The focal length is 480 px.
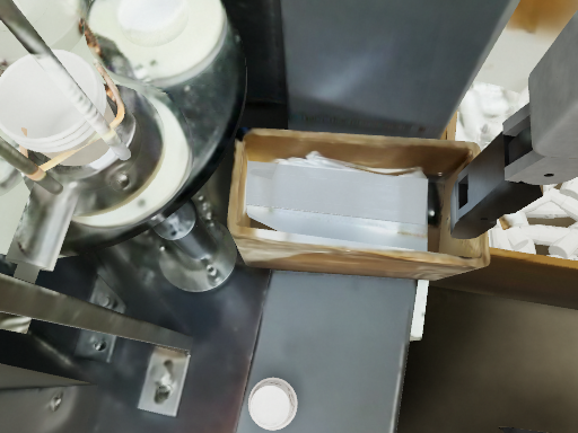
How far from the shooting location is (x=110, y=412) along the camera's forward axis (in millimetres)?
468

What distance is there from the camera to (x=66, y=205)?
245 mm

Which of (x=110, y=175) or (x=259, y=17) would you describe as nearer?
(x=110, y=175)

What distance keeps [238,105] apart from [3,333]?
0.366 meters

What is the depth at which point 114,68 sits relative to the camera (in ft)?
1.025

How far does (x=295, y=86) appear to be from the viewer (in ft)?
1.495

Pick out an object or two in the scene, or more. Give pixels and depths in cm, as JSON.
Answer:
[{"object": "white cup", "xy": [264, 403], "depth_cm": 43.6}]

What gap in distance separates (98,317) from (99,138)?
105mm

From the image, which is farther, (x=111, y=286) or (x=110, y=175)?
(x=111, y=286)

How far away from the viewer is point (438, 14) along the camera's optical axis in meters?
0.332

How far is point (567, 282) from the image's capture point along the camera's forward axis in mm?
948

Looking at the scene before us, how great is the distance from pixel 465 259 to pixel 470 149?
0.342ft

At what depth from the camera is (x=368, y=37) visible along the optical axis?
370mm

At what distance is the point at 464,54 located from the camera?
0.364 metres

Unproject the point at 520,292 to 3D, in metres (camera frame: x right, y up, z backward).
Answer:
(0.522, -0.171, -1.089)

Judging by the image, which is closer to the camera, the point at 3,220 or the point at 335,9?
the point at 3,220

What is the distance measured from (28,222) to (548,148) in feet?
0.817

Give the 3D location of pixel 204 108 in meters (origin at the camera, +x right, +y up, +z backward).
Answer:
(-0.055, 0.071, -0.319)
